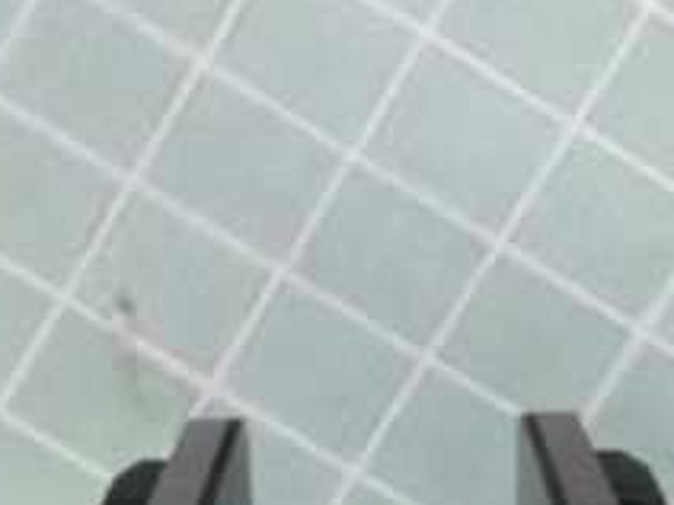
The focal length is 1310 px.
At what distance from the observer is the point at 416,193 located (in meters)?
0.36

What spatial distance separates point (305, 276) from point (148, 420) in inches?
2.42

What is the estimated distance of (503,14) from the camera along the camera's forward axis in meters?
0.36

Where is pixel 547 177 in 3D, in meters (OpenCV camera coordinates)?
(0.059, -0.021, 0.362)

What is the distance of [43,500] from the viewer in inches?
15.02

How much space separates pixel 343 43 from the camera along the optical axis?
0.36 metres

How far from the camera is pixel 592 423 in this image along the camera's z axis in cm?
36.9

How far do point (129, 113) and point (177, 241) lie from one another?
3.8 cm

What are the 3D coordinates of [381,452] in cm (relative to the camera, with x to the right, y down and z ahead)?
(1.3, 5.7, 37.4)

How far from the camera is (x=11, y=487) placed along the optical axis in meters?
0.38

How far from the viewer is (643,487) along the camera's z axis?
0.14 metres

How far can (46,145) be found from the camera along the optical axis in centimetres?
37.0

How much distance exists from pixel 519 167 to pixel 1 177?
14.4cm

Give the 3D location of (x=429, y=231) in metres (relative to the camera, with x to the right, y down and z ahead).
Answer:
(0.026, -0.006, 0.366)

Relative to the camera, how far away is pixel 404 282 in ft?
1.21
